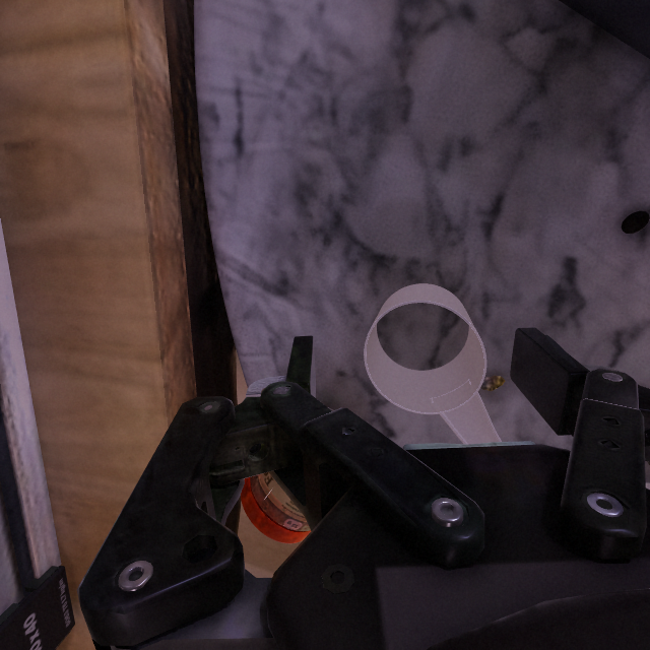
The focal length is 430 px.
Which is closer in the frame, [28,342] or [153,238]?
[153,238]

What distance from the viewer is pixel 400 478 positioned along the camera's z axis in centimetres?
7.7

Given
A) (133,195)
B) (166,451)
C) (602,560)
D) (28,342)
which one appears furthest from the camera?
(28,342)

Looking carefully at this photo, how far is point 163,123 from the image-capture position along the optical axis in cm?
17.6

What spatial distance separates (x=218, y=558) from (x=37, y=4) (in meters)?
0.20

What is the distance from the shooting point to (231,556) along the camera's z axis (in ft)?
0.23

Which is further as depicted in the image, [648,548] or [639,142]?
[639,142]

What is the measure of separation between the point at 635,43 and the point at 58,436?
0.29 meters

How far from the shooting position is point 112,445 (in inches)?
7.76

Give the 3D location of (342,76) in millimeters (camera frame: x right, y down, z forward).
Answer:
(8, -110, 190)

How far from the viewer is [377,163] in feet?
0.64

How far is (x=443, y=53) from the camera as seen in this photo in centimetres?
18.0

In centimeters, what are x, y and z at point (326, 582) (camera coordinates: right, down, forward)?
(0.0, 3.9, 6.6)

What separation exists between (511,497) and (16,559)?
0.22 meters

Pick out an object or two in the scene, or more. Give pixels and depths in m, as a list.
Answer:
- black bean [633, 220]: 0.176 m

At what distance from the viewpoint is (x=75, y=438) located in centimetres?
20.1

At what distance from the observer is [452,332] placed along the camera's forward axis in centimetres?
20.6

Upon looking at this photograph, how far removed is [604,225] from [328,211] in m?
0.12
